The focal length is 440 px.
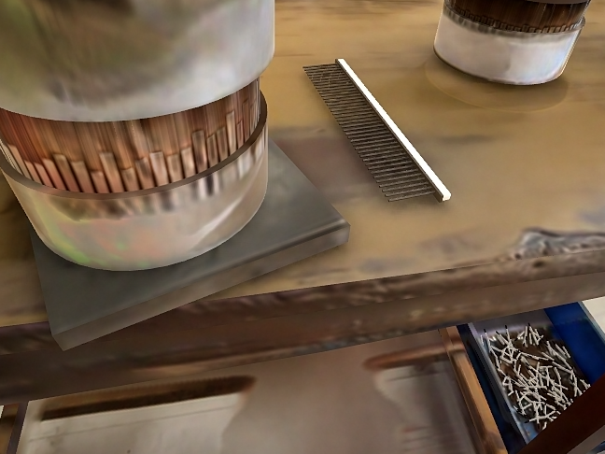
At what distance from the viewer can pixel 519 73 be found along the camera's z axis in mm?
295

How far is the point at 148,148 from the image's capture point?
132mm

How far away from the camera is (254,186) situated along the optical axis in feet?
0.570

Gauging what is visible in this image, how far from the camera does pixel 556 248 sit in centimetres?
19.4

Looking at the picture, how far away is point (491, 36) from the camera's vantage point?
0.937 ft

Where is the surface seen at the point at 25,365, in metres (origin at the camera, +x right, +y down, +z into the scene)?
(-0.148, 0.074, 0.242)

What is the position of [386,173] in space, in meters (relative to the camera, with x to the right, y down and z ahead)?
(0.044, -0.028, 0.229)

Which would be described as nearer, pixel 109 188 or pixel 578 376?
pixel 109 188

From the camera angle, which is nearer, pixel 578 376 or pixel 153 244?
pixel 153 244

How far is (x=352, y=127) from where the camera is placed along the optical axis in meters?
0.259

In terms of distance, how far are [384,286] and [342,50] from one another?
0.712ft

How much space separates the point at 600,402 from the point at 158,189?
570 millimetres

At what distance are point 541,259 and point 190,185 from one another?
0.153 metres

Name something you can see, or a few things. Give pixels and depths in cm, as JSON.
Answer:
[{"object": "metal comb", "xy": [408, 149], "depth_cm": 23.4}, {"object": "grey metal plate", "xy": [291, 196], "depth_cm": 19.5}]

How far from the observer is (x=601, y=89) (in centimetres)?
30.5

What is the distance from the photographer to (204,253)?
0.562 ft
